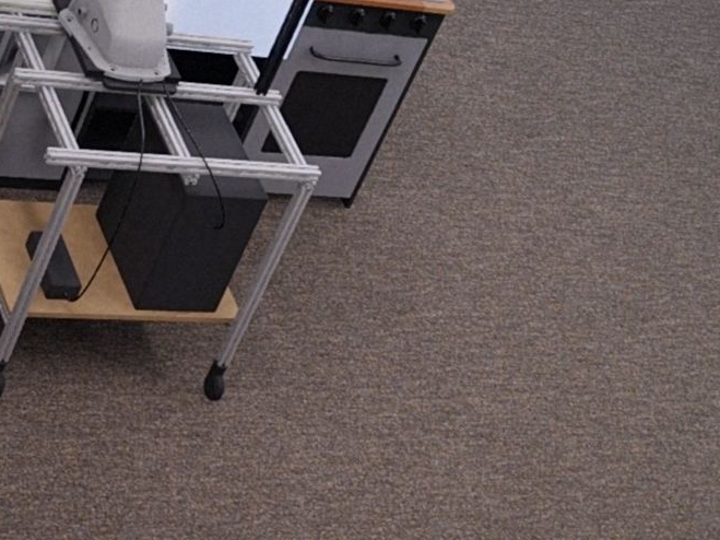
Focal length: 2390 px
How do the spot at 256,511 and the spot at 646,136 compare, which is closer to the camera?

The spot at 256,511 and the spot at 646,136 differ in depth, and the closer of them is the spot at 256,511.

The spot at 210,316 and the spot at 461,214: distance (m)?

The 3D distance between the spot at 210,316 and the spot at 461,214 comes to 1.01 m.

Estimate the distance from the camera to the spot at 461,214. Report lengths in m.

The z-distance from the camera to the spot at 461,214 is 5.04 m.

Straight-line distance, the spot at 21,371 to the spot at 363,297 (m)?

The Euclidean distance from the spot at 21,371 to the spot at 363,297 measures 0.81 m.

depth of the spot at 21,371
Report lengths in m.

The estimated depth of the spot at 21,371 from the camera is 4.15 m.

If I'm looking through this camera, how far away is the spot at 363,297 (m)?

In this image, the depth of the spot at 363,297 is roughly 4.69 m.

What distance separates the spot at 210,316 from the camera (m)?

The spot at 210,316 is at a depth of 4.18 m.

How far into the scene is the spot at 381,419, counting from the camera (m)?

The range from the camera to the spot at 381,419 is 4.43 m.

